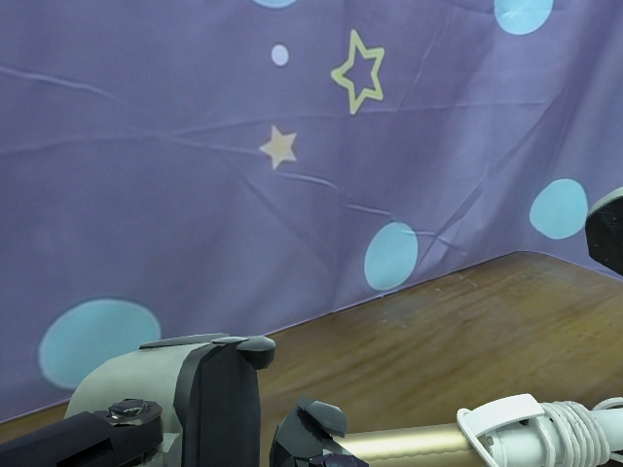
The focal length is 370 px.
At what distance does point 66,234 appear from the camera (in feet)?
0.860

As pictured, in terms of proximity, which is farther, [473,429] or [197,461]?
[473,429]

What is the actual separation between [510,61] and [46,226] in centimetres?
49.7

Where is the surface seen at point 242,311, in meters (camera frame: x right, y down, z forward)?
(-0.067, 0.076, 0.361)

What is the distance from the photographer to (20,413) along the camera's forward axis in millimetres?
287

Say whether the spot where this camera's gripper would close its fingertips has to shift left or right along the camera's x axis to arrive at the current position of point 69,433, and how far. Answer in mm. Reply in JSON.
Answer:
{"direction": "left", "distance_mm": 18}

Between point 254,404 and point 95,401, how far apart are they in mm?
36

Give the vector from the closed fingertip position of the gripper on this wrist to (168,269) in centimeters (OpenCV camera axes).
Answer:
(-10.8, -2.6, 20.6)

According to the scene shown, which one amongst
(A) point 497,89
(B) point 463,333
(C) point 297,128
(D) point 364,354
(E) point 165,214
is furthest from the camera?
(A) point 497,89

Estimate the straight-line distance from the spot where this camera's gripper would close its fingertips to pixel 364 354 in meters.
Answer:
0.267

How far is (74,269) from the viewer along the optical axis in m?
0.271

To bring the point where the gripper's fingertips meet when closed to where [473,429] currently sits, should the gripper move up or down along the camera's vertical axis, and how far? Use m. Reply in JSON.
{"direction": "down", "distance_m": 0.066}

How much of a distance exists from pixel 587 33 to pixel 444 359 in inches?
16.04

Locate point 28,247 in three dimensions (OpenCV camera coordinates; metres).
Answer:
(-0.193, 0.010, 0.252)

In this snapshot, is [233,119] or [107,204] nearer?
[107,204]

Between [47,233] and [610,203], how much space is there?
1.232 feet

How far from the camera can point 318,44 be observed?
0.311m

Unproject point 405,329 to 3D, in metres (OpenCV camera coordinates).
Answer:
(0.099, 0.101, 0.391)

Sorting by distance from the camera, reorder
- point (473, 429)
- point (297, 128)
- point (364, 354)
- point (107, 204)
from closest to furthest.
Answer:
point (473, 429) < point (107, 204) < point (297, 128) < point (364, 354)

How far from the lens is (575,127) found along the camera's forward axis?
1.644ft

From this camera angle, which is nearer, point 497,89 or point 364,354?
point 364,354

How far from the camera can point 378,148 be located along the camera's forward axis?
380 millimetres

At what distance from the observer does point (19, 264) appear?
25.3 centimetres

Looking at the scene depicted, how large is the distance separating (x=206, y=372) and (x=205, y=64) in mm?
263

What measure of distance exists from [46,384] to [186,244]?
15.1cm

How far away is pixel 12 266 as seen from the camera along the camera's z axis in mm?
251

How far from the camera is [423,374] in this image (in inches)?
12.98
